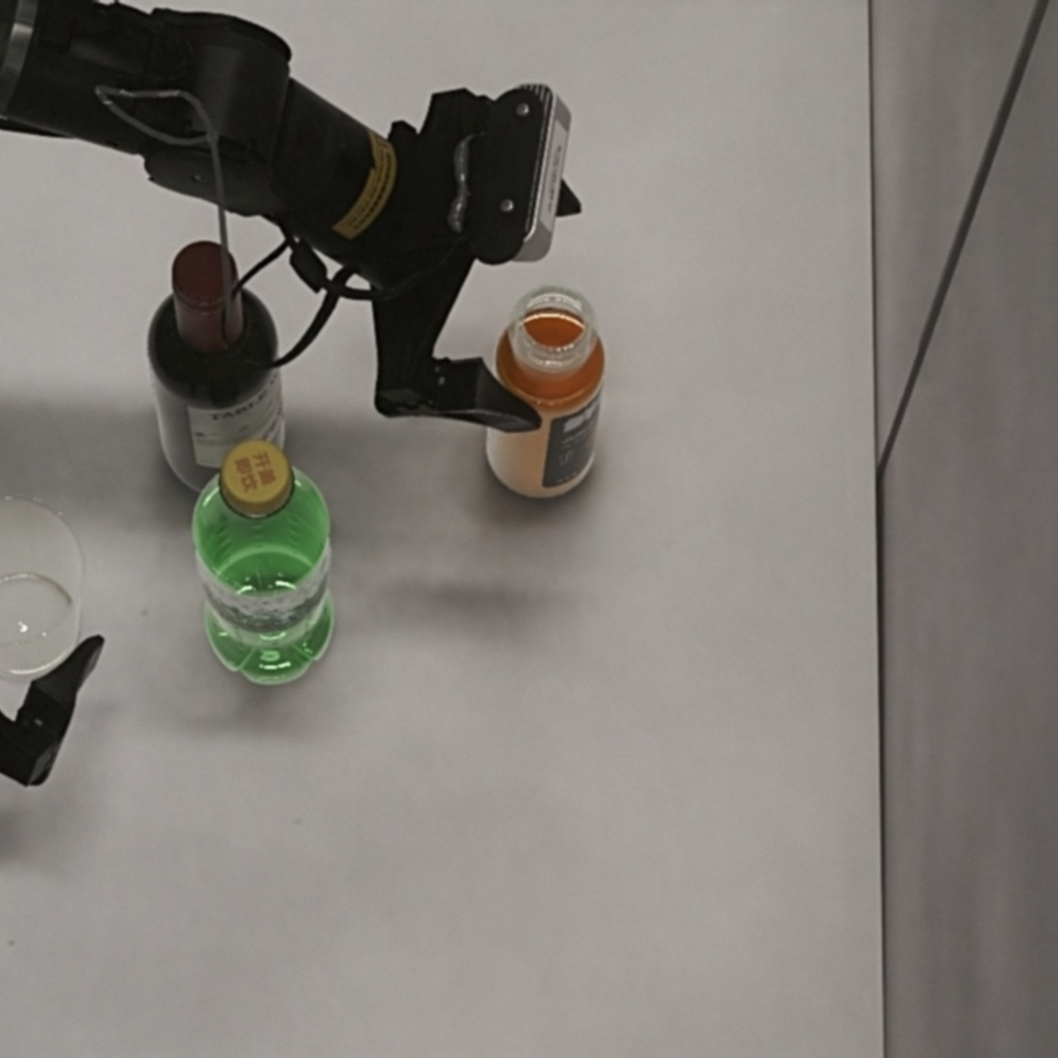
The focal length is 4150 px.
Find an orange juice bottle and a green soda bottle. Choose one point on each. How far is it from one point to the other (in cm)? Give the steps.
Orange juice bottle: pixel (546, 365), depth ≈ 190.4 cm
Green soda bottle: pixel (234, 534), depth ≈ 184.4 cm
Offset in the image plane ≈ 16.0 cm
Depth offset = 190.4 - 184.4 = 6.0 cm
Total distance = sqrt(offset in the image plane^2 + depth offset^2) = sqrt(16.0^2 + 6.0^2) = 17.1 cm
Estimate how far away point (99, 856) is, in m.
2.004
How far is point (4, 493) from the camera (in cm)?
206.0
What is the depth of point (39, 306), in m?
2.090
